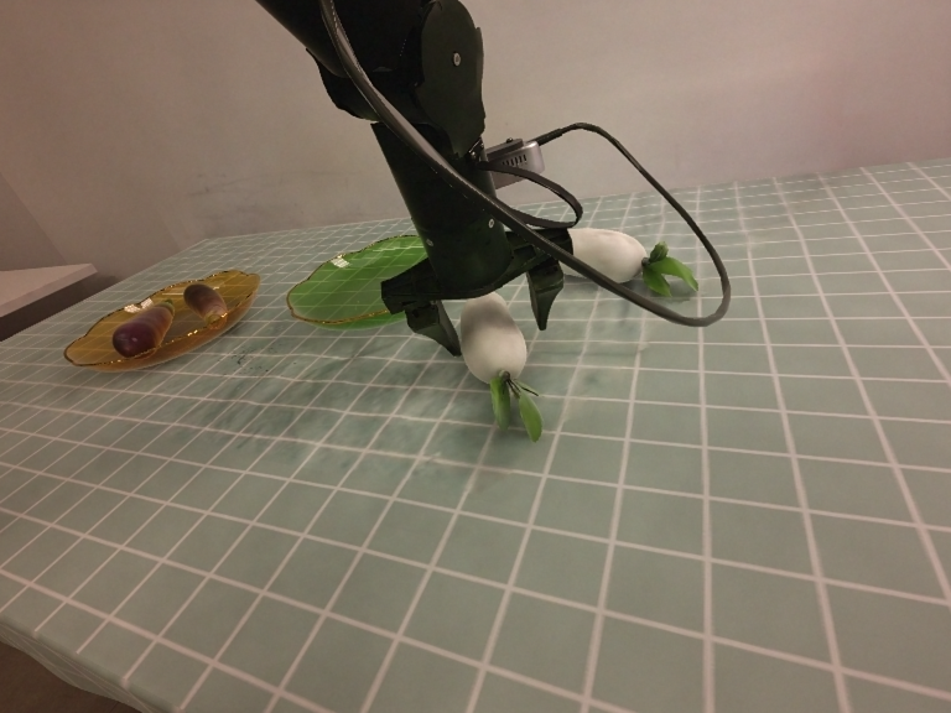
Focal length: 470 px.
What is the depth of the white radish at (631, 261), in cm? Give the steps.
Real size: about 4.1 cm
Edge pixels: (626, 280), (637, 241)
Size in pixels = sqrt((637 - 626)^2 + (280 - 241)^2) = 41 px
Distance from the camera = focal length * real size / size in pixels = 470 * 4.1 / 41 = 47.0 cm
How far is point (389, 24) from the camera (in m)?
0.193
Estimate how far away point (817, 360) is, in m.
0.342
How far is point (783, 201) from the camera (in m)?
0.589
